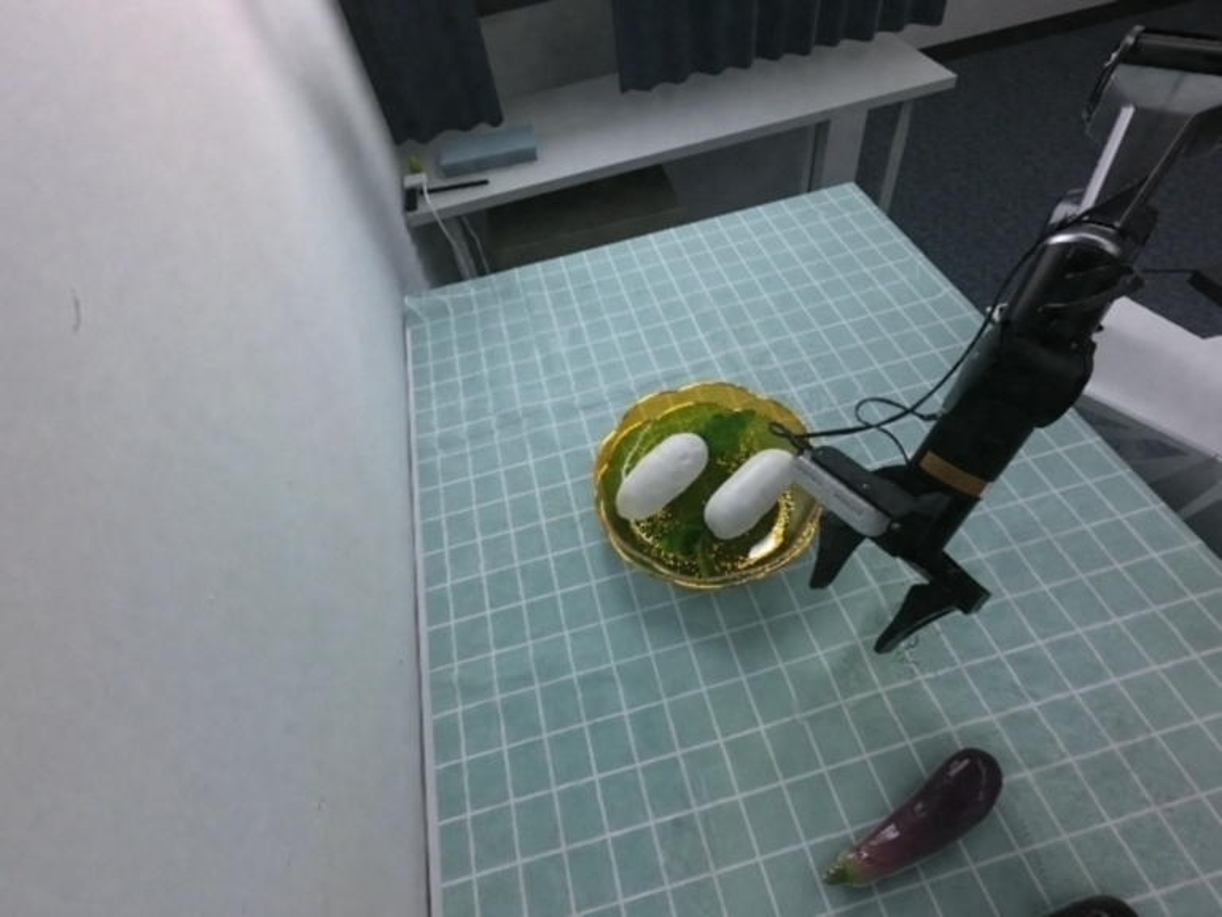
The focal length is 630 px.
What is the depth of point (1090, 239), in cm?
42.0
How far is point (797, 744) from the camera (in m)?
0.56
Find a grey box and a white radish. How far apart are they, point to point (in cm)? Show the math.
Grey box: pixel (482, 148), depth ≈ 133.9 cm
White radish: pixel (688, 449), depth ≈ 69.4 cm
Difference across the image ≈ 74.3 cm
Depth difference = 133.9 − 69.4 = 64.5 cm
Straight-line distance = √(difference across the image² + depth difference²) = √(74.3² + 64.5²) = 98.4 cm
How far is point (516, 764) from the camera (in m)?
0.58
